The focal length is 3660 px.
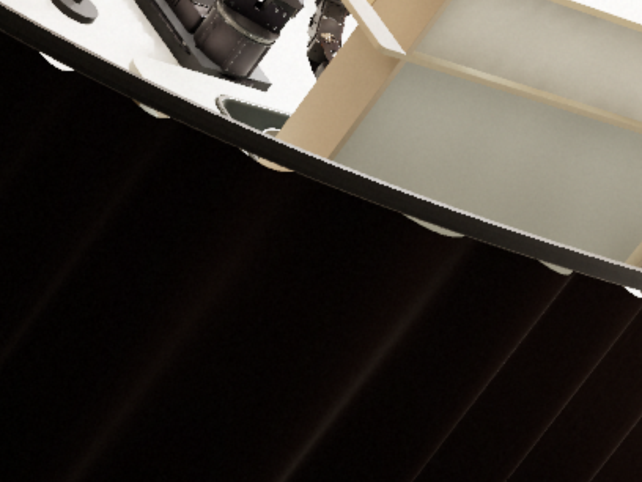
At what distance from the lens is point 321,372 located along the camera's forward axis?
3.448 m

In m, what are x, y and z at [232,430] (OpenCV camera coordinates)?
(-0.084, 0.180, 3.477)

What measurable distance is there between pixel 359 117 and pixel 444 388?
870 millimetres

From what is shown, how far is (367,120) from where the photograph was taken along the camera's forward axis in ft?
14.445

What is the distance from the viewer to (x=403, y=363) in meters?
3.541

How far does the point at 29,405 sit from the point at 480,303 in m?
0.447

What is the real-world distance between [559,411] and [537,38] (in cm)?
90.7

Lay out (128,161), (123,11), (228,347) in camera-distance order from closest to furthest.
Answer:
(128,161)
(228,347)
(123,11)

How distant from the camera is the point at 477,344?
3521mm

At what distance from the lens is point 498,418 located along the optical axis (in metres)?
3.630

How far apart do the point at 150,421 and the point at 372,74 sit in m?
0.976

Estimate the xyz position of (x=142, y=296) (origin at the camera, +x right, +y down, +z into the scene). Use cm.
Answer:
(-16.2, 5.1, 333.3)

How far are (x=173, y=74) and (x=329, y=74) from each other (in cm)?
25.3

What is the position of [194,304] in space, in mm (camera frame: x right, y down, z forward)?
(-116, 58, 3357)

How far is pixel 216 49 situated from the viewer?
491.8 cm

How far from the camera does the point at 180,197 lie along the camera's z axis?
3299 millimetres

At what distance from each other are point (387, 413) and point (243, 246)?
309mm

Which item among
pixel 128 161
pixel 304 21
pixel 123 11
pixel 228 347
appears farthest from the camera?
pixel 304 21

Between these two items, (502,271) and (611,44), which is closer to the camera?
(502,271)

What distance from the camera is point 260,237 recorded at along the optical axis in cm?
335.4

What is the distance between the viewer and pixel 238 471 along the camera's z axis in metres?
3.494

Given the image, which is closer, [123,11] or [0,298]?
[0,298]

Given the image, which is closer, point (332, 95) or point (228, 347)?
point (228, 347)
